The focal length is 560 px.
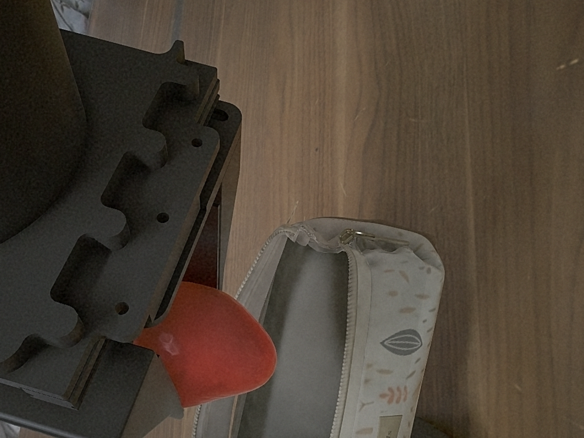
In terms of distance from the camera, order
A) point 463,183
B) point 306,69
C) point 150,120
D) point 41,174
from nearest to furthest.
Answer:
point 41,174 → point 150,120 → point 463,183 → point 306,69

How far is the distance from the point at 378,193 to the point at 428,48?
0.115 metres

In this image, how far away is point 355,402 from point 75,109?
183mm

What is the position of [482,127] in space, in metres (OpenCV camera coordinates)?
(0.126, -0.061, 0.373)

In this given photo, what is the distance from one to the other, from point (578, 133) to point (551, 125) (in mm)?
17

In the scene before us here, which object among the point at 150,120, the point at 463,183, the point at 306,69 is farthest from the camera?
the point at 306,69

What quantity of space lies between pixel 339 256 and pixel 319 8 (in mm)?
313

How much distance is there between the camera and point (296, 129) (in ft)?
1.641

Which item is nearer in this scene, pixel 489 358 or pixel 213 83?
pixel 213 83

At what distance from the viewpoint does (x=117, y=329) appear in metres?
0.099

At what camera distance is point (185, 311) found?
0.164 meters

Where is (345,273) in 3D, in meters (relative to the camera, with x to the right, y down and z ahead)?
(0.028, 0.028, 0.288)

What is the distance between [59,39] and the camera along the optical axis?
0.313 ft

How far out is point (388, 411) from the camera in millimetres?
247

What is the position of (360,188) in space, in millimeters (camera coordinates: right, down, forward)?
(52, -23, 433)

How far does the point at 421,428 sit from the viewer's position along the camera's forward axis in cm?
33.2

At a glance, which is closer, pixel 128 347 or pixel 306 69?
pixel 128 347

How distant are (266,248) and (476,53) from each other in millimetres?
233

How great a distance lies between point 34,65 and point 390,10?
1.366 ft

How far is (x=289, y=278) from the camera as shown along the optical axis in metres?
0.300

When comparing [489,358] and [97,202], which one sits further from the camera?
[489,358]

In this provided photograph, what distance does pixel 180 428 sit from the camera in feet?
1.671

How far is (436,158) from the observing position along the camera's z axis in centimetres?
39.2
